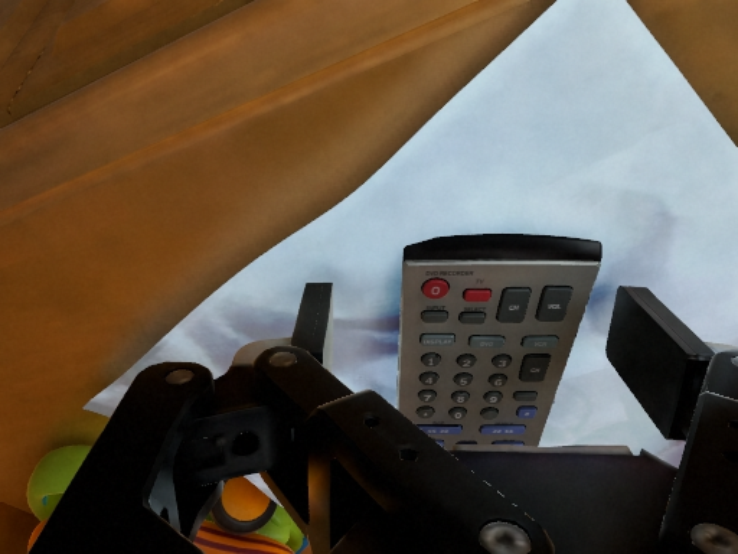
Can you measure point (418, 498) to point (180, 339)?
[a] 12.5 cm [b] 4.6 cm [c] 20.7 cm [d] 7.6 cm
[a] 12.5 cm
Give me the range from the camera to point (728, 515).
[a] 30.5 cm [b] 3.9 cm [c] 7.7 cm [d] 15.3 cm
[c] 7.7 cm
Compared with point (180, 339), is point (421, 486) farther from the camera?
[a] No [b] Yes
[a] No
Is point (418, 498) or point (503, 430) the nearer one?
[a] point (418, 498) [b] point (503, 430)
[a] point (418, 498)
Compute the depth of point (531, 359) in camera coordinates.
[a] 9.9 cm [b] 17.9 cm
[b] 17.9 cm
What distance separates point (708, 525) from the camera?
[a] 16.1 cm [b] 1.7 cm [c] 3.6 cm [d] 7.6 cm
[d] 7.6 cm
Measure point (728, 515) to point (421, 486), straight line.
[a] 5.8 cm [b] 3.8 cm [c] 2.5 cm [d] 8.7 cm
[b] 3.8 cm
